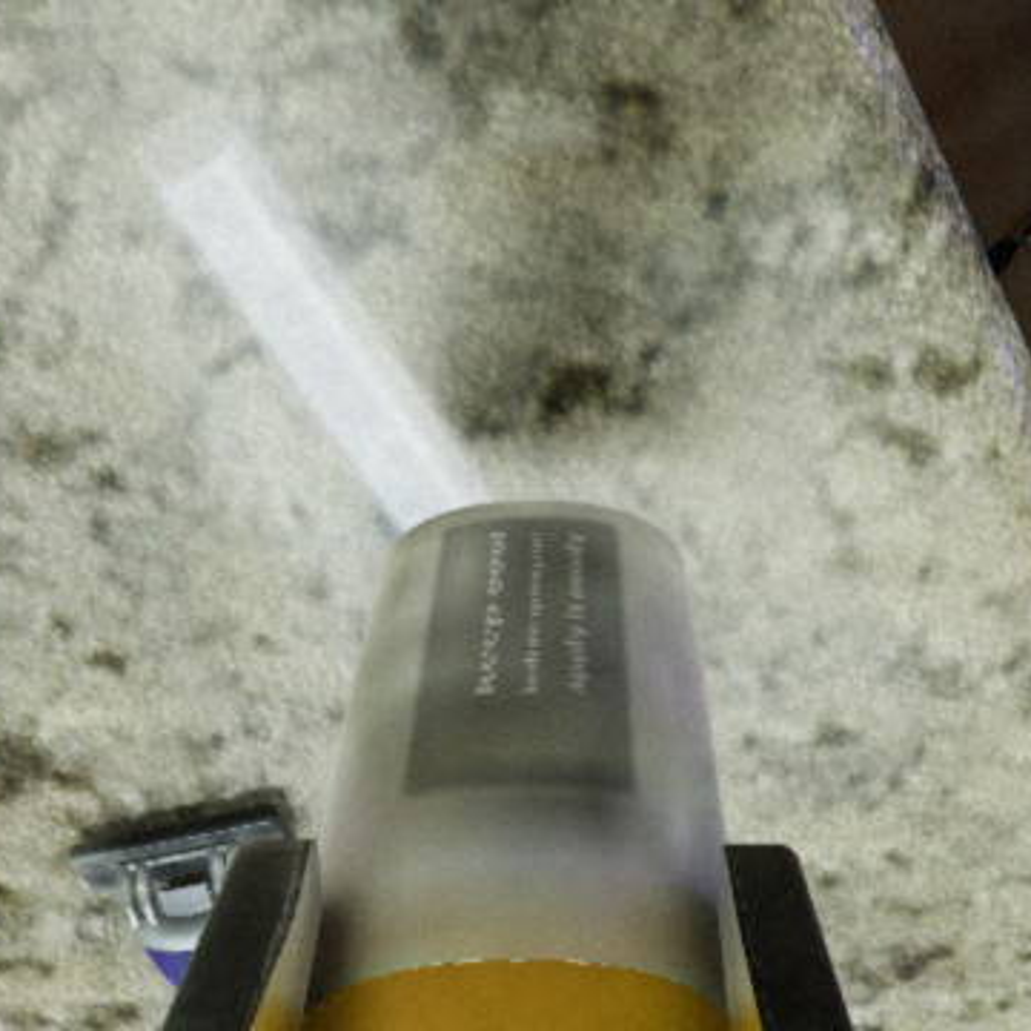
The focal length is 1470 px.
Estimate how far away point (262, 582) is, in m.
0.242
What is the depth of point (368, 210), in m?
0.212
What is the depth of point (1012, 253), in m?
1.079
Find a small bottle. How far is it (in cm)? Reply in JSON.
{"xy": [528, 723], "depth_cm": 15.2}
